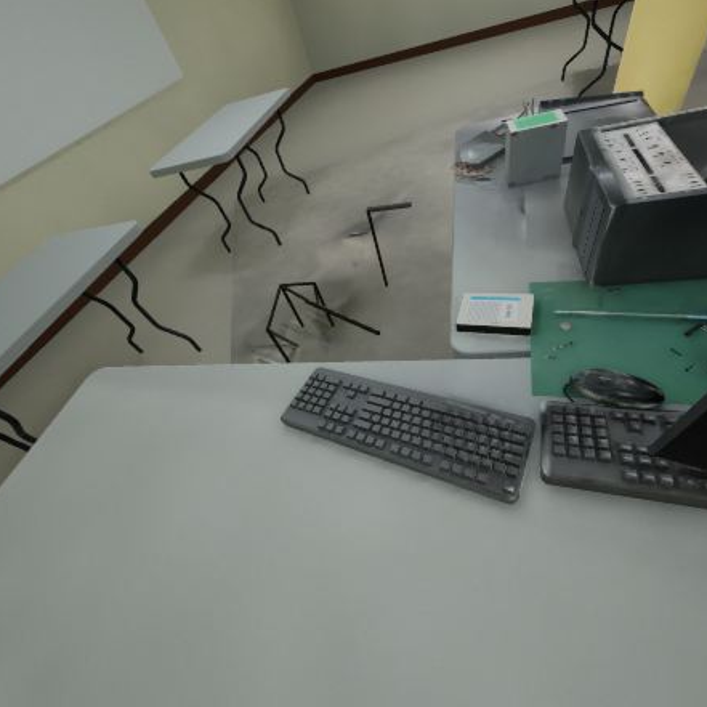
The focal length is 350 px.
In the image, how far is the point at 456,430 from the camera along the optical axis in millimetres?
584

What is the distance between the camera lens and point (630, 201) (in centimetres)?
60.0

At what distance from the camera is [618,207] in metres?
0.603

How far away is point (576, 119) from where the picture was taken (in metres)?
1.217

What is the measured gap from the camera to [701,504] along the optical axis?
42.1 cm

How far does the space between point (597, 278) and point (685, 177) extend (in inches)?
7.95

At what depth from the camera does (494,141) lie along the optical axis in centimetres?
124.2

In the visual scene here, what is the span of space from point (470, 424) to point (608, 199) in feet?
1.545

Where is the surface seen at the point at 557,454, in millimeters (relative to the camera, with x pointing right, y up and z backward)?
(302, -151, -495)

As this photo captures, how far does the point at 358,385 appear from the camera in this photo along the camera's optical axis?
70.1cm

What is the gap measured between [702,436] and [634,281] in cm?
47.4

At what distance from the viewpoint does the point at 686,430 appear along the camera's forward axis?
0.350 meters

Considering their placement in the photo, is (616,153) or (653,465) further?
(616,153)

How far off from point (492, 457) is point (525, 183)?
897 mm

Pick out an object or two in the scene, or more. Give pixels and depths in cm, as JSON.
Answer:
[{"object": "keyboard", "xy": [473, 446], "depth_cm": 54.6}, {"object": "black computer mouse", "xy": [621, 393], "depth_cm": 53.3}, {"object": "hard drive", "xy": [497, 311], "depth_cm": 72.4}, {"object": "grey case panel", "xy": [601, 100], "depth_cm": 125.3}, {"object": "grey power supply box", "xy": [541, 159], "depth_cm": 100.1}]

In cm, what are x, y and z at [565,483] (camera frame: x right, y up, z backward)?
(30.8, -18.9, -48.2)

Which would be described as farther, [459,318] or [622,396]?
[459,318]

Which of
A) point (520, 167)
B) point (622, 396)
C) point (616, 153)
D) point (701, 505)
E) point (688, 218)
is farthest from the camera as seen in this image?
point (520, 167)
